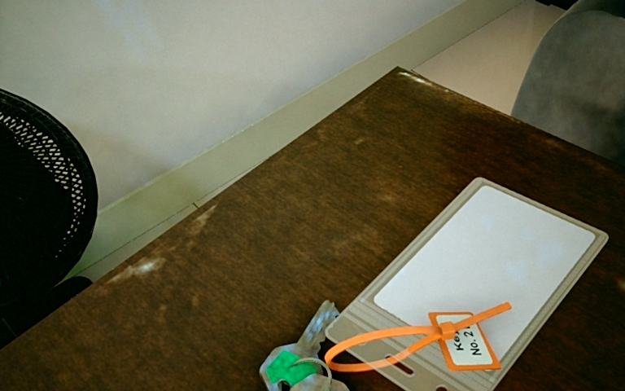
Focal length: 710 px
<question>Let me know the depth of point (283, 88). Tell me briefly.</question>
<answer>Relative to the camera, point (283, 88) sits at a depth of 144.7 cm.</answer>
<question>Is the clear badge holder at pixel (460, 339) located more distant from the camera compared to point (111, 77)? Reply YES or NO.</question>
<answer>NO</answer>
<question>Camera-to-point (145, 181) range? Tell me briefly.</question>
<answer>The estimated depth of point (145, 181) from the camera is 134.4 cm.</answer>
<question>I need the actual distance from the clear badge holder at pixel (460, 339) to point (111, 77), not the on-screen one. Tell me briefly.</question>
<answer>Going straight from the clear badge holder at pixel (460, 339) to point (111, 77) covers 102.3 cm.</answer>
